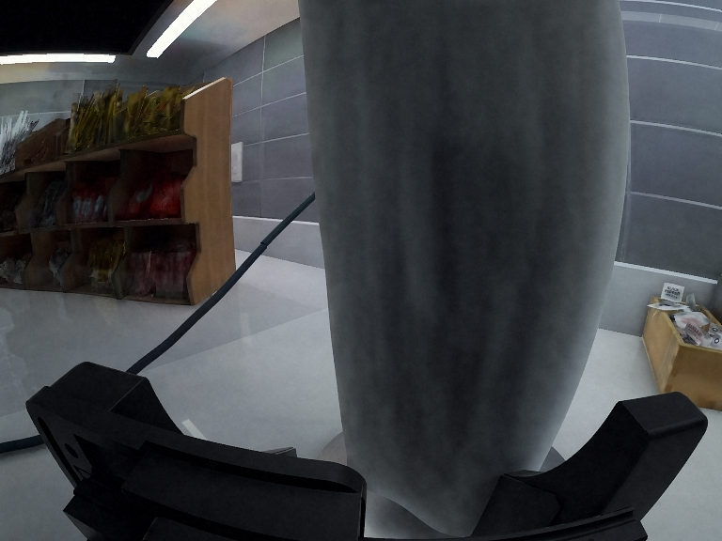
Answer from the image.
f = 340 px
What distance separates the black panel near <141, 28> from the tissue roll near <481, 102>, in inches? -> 37.7 in
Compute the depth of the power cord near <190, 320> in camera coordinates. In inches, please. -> 11.4 in
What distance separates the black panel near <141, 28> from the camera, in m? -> 0.575 m
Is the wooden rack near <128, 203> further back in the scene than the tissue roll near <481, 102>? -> Yes
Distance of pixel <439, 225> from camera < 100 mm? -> Yes
